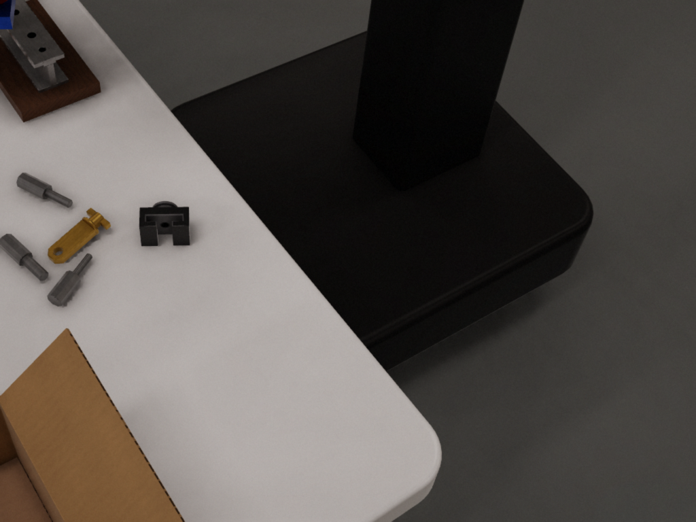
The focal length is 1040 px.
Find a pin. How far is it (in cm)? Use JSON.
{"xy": [41, 189], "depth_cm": 96.4}
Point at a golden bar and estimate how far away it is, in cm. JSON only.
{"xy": [78, 240], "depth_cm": 93.7}
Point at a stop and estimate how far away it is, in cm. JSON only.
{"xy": [154, 222], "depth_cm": 93.3}
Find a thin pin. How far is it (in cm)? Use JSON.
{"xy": [62, 292], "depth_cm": 90.2}
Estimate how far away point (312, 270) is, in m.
1.623
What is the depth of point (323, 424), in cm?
86.6
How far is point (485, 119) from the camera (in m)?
1.718
